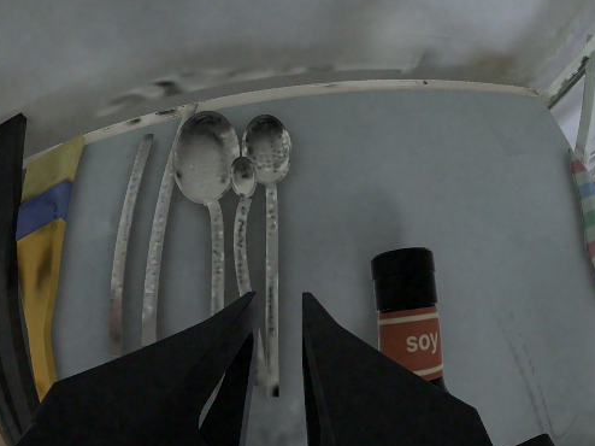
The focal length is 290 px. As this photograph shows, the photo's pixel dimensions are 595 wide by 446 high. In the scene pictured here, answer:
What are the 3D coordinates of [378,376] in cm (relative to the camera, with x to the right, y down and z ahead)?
(1.2, 2.4, 3.9)

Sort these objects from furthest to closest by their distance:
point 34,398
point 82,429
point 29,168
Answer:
point 29,168
point 34,398
point 82,429

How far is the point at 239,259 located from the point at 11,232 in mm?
171

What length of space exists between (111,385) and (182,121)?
188mm

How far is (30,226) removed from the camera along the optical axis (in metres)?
0.140

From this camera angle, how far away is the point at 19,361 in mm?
109

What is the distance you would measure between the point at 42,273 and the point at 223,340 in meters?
0.164

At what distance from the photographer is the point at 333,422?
0.095 feet

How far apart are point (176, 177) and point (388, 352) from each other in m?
0.147

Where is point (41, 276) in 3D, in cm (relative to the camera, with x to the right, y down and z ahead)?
(-16.1, 3.4, 13.2)

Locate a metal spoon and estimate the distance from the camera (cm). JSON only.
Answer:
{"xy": [266, 129], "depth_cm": 18.0}

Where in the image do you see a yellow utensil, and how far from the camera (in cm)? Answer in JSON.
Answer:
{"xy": [43, 193], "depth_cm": 14.9}

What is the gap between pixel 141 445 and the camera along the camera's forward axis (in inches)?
0.91

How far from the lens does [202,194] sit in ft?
0.551

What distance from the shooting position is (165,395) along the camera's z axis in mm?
32

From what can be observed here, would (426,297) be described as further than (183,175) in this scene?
No

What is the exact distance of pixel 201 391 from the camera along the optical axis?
43mm

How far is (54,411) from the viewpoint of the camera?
0.023 m

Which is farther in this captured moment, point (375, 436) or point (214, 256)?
point (214, 256)
